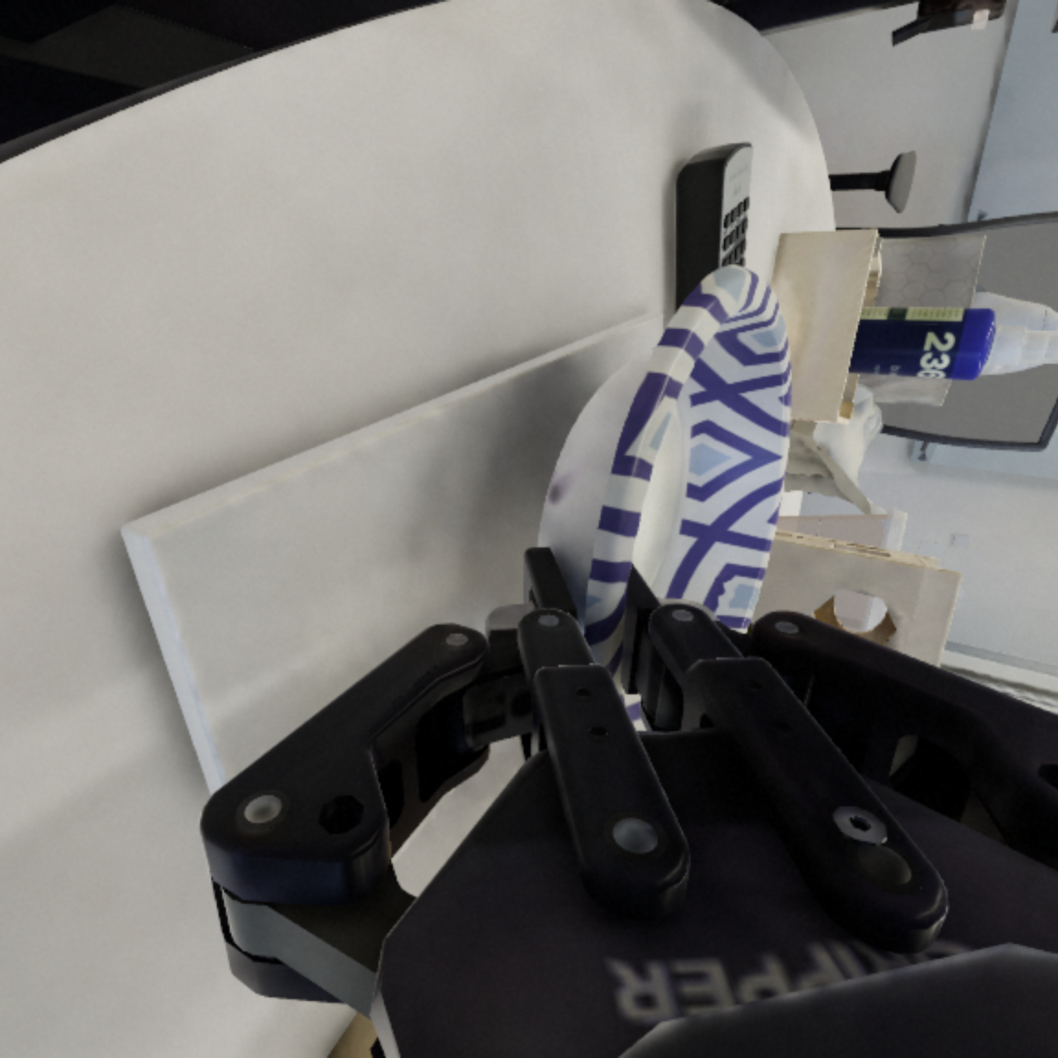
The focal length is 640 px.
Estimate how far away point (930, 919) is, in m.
0.06
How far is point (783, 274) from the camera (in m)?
0.47
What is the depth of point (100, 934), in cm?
11.1
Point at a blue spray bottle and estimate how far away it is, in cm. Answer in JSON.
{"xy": [924, 353], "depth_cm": 46.6}
